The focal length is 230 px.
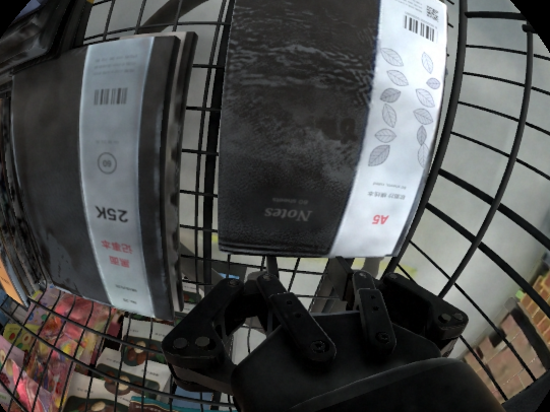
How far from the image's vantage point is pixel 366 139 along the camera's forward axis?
0.390ft

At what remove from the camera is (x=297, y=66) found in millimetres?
101

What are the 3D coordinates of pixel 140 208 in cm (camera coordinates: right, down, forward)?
(-8.0, 0.0, 11.8)

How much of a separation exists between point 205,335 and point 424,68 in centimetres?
18.4

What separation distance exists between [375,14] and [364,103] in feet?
0.195

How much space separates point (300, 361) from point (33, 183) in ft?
0.678

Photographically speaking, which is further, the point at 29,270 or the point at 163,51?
the point at 29,270

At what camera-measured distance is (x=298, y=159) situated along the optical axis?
12.1 cm

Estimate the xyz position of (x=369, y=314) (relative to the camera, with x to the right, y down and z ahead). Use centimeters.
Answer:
(3.9, 4.4, 7.9)

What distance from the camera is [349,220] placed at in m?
0.140

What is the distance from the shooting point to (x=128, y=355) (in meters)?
0.249

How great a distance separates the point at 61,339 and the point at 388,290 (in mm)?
456

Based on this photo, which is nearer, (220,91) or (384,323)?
(384,323)

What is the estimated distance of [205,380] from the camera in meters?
0.060

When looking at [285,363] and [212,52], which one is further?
[212,52]

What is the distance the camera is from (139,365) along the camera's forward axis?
24.6 cm

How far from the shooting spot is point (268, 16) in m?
0.089
